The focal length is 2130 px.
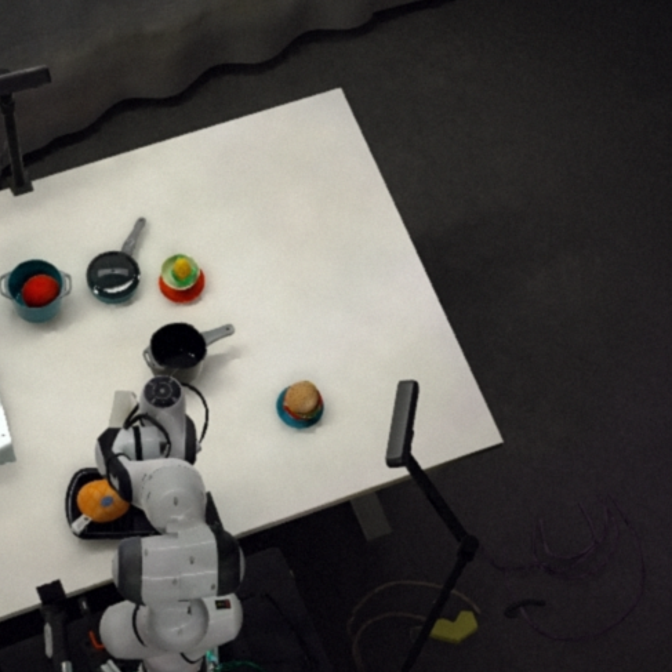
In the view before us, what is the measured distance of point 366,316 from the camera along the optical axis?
4.506m

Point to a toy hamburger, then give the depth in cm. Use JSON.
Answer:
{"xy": [305, 393], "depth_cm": 434.3}

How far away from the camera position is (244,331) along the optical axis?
447.2cm

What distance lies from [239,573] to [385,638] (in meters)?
1.547

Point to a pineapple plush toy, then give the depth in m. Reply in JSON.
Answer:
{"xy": [98, 496], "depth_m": 4.198}

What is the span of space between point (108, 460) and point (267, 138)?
115.5 cm

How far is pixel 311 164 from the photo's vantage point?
183.42 inches

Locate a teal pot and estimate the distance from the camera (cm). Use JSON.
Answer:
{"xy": [32, 316], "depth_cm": 441.0}

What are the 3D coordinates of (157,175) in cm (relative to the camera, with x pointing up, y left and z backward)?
(34.8, 38.6, -462.2)

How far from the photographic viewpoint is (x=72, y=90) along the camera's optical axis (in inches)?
207.72

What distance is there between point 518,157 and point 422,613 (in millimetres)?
1286

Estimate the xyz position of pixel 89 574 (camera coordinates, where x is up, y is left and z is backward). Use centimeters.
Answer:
(-47.3, 48.9, -421.8)

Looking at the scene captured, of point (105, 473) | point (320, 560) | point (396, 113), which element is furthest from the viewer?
point (396, 113)

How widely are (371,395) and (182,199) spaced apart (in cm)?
60.8

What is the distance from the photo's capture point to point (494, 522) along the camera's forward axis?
5.144 m

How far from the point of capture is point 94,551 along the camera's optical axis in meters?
4.240

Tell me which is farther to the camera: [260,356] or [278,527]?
[278,527]

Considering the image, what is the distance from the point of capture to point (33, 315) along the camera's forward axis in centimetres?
440.3

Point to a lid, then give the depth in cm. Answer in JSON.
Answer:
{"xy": [106, 283], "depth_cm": 446.0}

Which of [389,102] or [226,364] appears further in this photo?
[389,102]

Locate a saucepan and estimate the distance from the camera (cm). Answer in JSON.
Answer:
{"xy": [173, 345], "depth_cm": 444.0}

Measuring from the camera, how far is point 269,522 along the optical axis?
429.1 centimetres
